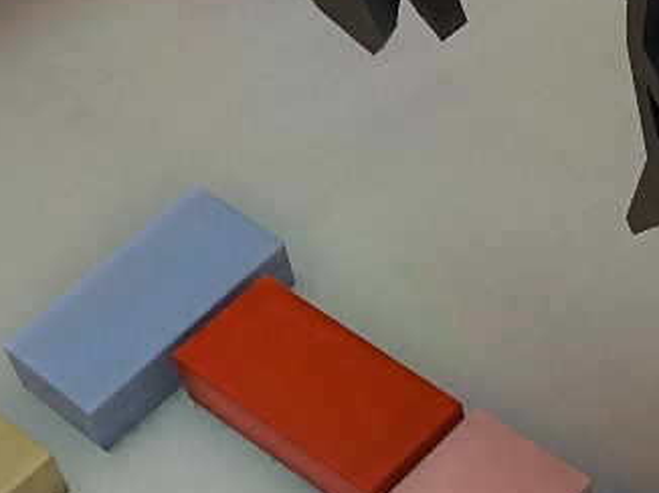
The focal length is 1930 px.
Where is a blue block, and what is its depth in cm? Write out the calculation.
Position in the image: (130, 296)
Endpoints: (47, 405), (254, 220)
Size in pixels = sqrt((254 - 47)^2 + (405 - 220)^2) = 278 px
Real size: about 6.0 cm
Depth = focal length * real size / size in pixels = 1930 * 6.0 / 278 = 41.7 cm
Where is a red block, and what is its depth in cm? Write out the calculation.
Position in the image: (383, 421)
Endpoints: (269, 456), (357, 333)
Size in pixels = sqrt((357 - 269)^2 + (456 - 333)^2) = 151 px
Real size: about 3.1 cm
Depth = focal length * real size / size in pixels = 1930 * 3.1 / 151 = 39.6 cm
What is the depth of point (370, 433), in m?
0.38
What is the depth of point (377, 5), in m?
0.26
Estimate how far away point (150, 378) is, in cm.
40.3
